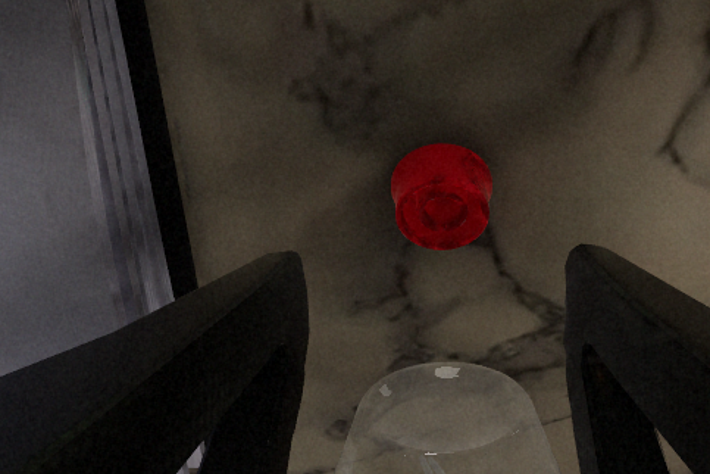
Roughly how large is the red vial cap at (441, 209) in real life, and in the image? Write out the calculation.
Real span: about 1.9 cm
Endpoints: (441, 143), (441, 249)
Span in the image = 249 - 143 = 106 px
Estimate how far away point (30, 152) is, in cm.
8.4
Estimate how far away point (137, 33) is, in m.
0.09
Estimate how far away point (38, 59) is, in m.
0.07
